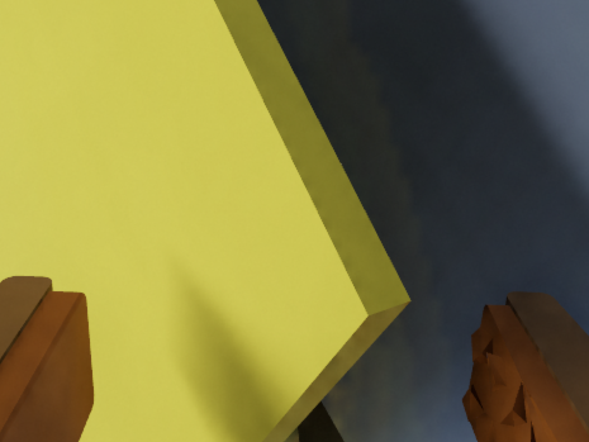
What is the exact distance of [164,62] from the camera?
63 millimetres

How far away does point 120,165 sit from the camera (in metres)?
0.08

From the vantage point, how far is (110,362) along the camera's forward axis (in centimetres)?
9.4

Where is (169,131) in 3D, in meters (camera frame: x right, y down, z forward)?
(-0.012, -0.009, 0.065)

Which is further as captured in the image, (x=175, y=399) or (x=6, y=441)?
(x=175, y=399)

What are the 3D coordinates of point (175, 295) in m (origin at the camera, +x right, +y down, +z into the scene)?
(-0.012, 0.008, 0.071)

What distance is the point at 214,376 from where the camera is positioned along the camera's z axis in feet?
0.22

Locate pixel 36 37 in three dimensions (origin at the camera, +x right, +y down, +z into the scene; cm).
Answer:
(-3.5, -2.5, 9.3)

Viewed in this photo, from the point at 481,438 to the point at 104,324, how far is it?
5.4cm

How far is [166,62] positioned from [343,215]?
25 mm

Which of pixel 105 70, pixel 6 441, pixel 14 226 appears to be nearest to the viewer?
pixel 6 441

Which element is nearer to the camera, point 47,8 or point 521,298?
point 521,298

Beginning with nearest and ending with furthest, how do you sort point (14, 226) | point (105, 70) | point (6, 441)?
point (6, 441)
point (105, 70)
point (14, 226)

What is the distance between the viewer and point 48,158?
3.91 inches

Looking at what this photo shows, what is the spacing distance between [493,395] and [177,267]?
32 millimetres

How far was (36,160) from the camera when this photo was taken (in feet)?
0.34

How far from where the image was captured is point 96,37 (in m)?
0.08

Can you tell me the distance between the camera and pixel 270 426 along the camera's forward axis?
0.06 metres

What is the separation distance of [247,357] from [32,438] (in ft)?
0.06

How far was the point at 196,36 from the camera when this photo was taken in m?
0.06

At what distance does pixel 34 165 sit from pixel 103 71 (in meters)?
0.04

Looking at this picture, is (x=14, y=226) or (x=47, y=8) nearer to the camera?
(x=47, y=8)
